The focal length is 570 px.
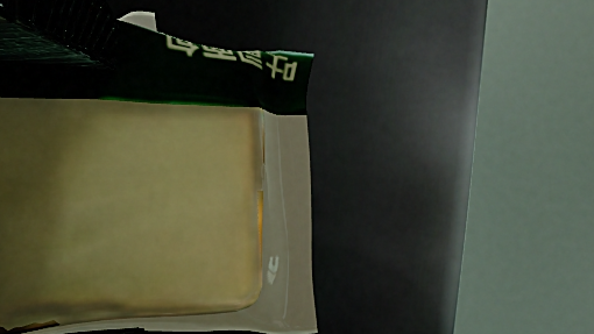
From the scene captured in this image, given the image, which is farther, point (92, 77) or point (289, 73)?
point (289, 73)

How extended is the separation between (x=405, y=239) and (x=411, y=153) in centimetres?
6.7

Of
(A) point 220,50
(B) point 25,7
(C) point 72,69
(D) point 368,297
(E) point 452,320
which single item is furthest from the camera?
(E) point 452,320

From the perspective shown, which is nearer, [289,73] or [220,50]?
[220,50]

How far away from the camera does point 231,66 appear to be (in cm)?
19.1

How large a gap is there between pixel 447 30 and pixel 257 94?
31.3cm

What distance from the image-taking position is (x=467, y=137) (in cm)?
46.6

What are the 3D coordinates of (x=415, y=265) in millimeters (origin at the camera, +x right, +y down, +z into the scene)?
(91, 76, 437)

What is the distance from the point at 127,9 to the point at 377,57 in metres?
0.18

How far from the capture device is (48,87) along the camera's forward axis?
16.4 cm

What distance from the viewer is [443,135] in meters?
0.46

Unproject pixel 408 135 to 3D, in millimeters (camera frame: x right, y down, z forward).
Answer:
(87, -25, 442)

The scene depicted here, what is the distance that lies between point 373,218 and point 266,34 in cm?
15.4

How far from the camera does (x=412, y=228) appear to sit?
43.9cm

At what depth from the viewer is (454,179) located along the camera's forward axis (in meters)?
0.46

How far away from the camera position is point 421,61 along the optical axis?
0.45 metres

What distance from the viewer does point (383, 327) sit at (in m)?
0.42

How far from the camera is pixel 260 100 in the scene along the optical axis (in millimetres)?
199

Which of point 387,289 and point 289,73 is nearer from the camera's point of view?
point 289,73

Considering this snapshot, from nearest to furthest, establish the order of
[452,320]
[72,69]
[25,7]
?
1. [25,7]
2. [72,69]
3. [452,320]

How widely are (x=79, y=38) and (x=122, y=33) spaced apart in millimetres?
24

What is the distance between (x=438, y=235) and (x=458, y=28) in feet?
0.57

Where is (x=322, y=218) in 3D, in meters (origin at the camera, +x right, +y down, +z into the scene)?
(0.018, 0.036, 0.405)
